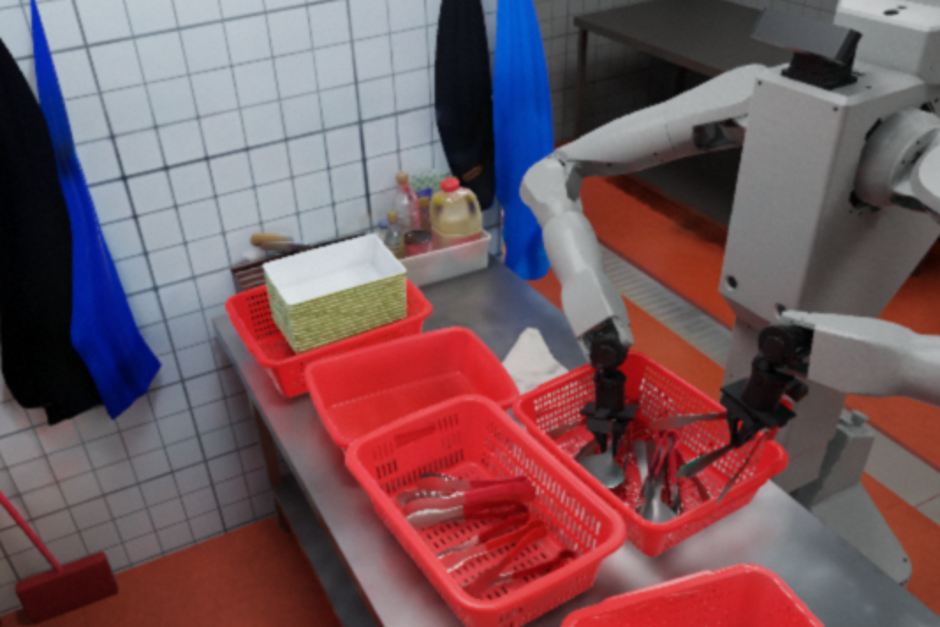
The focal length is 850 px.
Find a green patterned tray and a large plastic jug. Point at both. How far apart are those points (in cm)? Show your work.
Green patterned tray: at (365, 259), depth ≈ 212.5 cm
Large plastic jug: at (456, 226), depth ≈ 226.4 cm
Difference in the image plane ≈ 26.2 cm
Depth difference = 226.4 − 212.5 = 13.9 cm
Total distance = √(difference in the image plane² + depth difference²) = √(26.2² + 13.9²) = 29.7 cm
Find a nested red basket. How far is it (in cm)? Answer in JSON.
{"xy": [756, 590], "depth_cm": 122.9}
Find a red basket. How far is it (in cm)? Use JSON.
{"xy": [418, 457], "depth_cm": 166.9}
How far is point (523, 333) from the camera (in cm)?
209.5
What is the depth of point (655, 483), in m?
1.654
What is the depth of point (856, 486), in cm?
204.5
